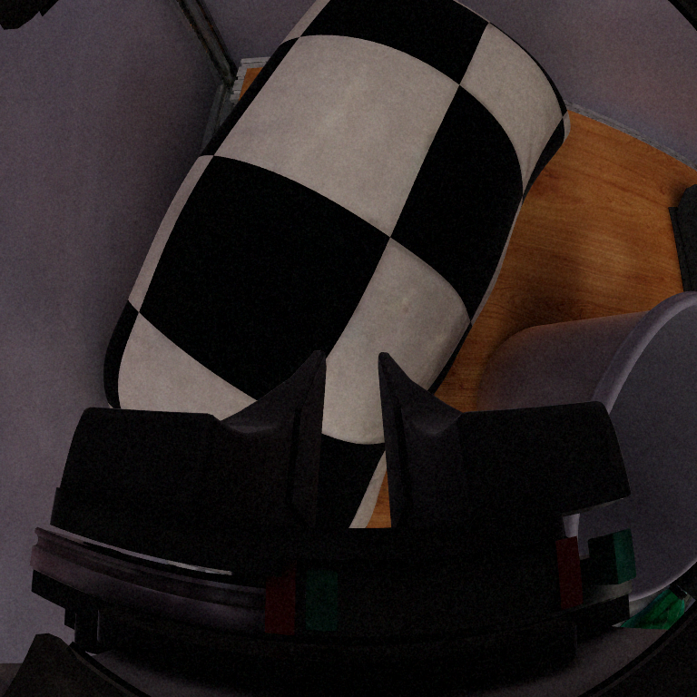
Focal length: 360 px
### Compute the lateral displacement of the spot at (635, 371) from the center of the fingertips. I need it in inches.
14 in right

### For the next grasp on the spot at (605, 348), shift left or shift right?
right

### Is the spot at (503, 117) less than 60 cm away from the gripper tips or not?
yes

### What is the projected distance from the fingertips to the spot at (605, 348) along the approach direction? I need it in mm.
32 mm

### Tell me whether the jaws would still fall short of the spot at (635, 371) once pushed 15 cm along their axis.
no

